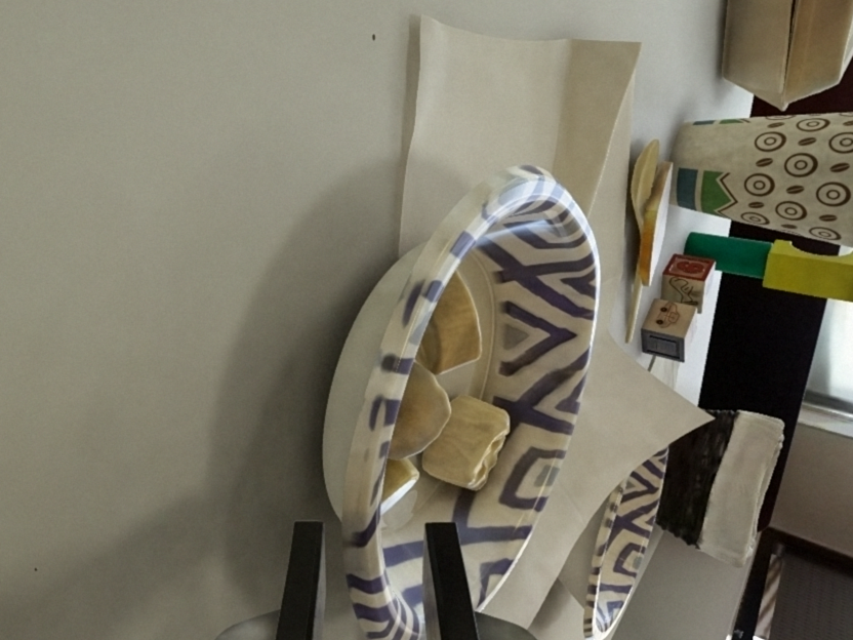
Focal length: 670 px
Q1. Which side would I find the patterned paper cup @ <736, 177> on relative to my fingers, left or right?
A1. right

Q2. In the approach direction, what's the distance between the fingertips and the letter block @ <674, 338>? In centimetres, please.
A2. 31.3

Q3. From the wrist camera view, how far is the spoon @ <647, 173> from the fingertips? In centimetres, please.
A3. 32.6

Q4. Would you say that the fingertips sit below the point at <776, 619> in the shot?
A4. no

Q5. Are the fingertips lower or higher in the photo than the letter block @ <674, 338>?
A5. lower

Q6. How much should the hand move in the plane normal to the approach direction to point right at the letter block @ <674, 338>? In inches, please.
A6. 8.5 right, then 3.3 down

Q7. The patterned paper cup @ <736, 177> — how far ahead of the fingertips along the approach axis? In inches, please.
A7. 11.8

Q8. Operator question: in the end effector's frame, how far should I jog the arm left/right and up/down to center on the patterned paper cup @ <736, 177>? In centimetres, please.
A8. 23.1 right, then 3.3 up

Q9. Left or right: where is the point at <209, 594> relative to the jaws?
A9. left

